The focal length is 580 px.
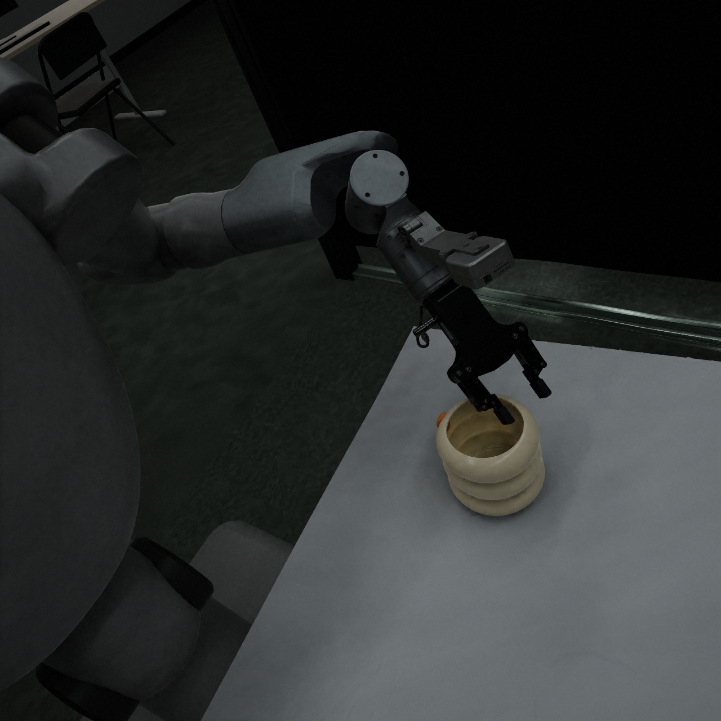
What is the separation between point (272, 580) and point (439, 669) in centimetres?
59.4

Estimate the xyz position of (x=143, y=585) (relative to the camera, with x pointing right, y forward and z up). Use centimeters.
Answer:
(-20.4, 54.8, -21.2)

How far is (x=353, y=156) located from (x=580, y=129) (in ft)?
3.03

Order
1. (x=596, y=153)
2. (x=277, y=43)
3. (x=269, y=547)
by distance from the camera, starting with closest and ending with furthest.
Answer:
(x=269, y=547), (x=596, y=153), (x=277, y=43)

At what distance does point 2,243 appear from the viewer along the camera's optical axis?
361mm

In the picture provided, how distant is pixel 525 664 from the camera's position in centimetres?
51.7

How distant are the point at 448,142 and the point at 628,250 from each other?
53.8cm

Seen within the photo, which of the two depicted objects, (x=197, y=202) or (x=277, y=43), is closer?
(x=197, y=202)

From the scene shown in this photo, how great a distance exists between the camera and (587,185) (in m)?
1.40

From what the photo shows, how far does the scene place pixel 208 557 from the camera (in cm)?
114.3

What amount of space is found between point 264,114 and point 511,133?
712 mm

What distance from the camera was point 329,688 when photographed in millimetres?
551

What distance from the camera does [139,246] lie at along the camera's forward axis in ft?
2.01

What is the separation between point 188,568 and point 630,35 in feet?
4.07

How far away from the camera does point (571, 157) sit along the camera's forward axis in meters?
1.37

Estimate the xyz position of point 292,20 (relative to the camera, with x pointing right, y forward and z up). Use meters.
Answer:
(-0.174, 1.477, 0.863)

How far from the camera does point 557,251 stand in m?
1.59

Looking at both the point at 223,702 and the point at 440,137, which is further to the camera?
the point at 440,137

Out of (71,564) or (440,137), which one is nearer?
(71,564)

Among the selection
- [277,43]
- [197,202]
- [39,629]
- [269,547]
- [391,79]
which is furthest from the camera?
[277,43]

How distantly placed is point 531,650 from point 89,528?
1.278 feet

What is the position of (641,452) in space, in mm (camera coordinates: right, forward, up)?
(301, 625, -99)

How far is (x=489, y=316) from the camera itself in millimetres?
586
